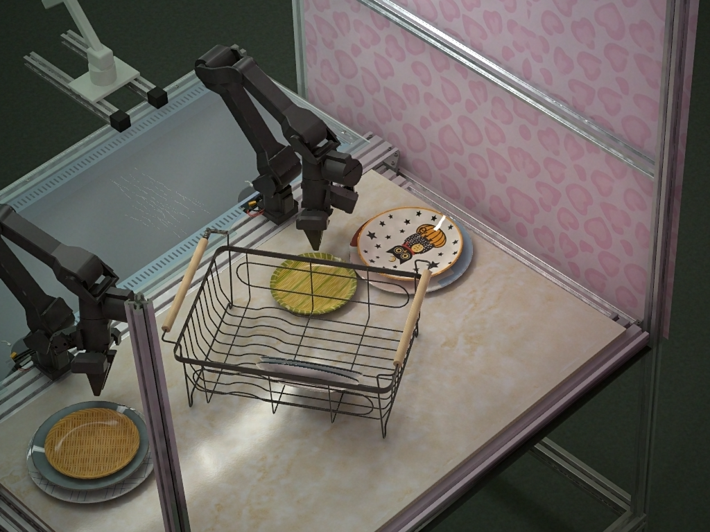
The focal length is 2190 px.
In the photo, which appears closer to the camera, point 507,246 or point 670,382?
point 507,246

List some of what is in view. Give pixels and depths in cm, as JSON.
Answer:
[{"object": "black wire dish rack", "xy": [188, 276], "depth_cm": 420.5}, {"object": "orange yellow woven pattern plate", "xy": [73, 437], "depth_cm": 415.5}]

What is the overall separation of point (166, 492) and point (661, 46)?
4.132ft

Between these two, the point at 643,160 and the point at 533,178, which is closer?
the point at 643,160

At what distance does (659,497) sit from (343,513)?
121.1 centimetres

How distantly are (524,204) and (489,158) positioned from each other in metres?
0.121

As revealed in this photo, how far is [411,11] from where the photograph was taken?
444.8 cm

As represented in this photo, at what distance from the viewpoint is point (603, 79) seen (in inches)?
162.29

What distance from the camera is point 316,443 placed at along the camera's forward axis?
4151mm

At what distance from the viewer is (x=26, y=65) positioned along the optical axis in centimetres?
499.1

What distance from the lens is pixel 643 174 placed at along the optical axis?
4.114 metres

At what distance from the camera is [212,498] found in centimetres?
406.5

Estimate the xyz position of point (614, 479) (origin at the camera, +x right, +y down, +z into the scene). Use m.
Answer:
(0.598, 0.493, 5.044)

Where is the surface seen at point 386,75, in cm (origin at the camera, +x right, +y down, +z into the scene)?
(6.7, -40.6, 465.3)

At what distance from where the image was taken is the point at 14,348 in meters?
4.426

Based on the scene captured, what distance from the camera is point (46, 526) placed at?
4.046 m

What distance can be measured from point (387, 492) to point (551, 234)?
0.747 meters

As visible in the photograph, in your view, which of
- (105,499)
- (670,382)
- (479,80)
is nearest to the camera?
(105,499)
